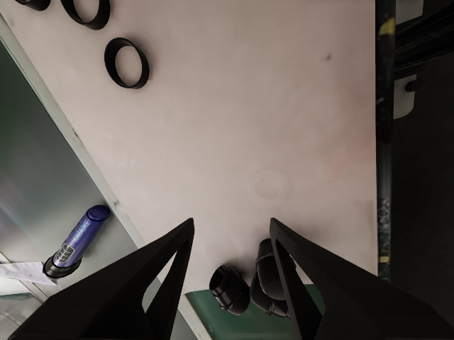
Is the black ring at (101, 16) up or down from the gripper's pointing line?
up
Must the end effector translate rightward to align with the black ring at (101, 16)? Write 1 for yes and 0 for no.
0
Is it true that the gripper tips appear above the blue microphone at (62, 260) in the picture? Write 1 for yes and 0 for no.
1
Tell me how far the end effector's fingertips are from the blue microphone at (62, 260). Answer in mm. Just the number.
345
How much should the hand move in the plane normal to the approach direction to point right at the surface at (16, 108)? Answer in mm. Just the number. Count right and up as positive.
[-315, 92]
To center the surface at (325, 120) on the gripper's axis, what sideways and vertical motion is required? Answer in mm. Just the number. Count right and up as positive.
[97, 77]
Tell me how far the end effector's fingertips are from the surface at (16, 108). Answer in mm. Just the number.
351
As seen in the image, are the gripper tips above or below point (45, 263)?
above
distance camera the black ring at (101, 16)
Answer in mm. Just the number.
136
